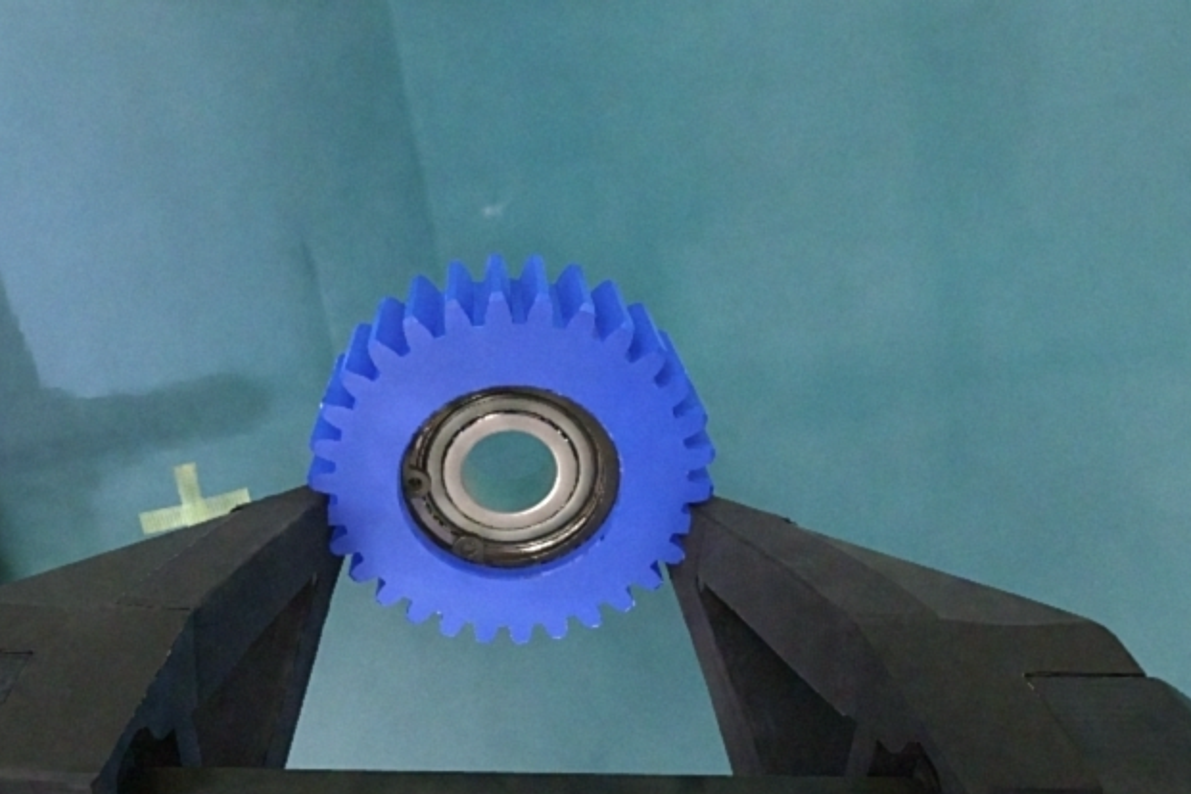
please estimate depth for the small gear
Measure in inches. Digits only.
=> 5.5
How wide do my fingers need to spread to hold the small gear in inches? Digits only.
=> 2.4
